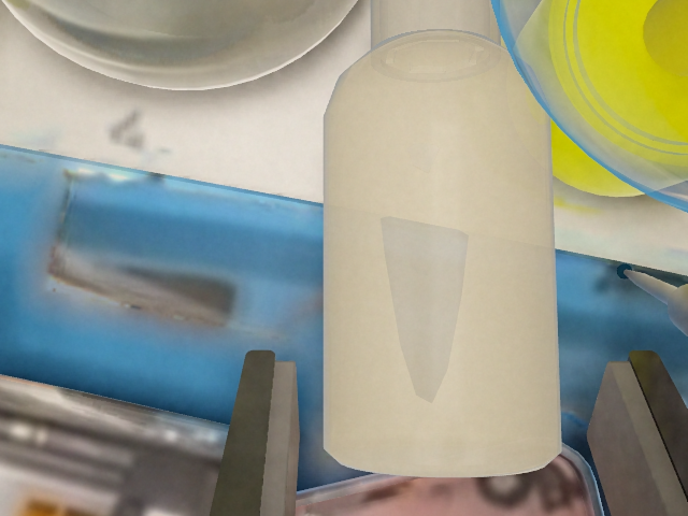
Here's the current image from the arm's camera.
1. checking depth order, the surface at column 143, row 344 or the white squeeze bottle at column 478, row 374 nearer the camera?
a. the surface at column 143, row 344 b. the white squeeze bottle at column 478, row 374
b
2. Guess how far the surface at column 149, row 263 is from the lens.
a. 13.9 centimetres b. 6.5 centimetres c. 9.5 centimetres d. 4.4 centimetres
a
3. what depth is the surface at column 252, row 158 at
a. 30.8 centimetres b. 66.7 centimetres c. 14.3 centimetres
c
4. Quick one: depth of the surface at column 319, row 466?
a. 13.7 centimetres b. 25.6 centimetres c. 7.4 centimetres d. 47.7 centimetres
a
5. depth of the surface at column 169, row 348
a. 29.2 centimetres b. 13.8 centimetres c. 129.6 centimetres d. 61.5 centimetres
b
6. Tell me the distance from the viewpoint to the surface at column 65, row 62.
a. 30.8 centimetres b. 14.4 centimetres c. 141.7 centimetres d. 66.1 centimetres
b
